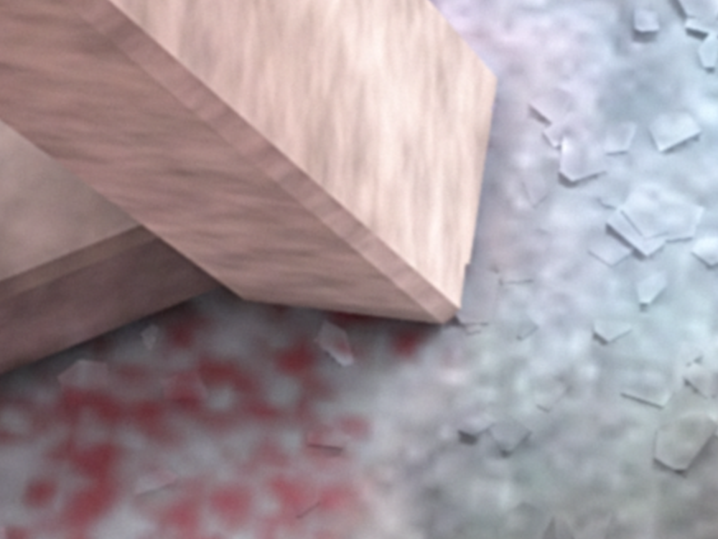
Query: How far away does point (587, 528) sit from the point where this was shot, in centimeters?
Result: Approx. 103.0 cm
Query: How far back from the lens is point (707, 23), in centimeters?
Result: Approx. 109.6 cm
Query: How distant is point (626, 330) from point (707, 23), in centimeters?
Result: Approx. 8.6 cm
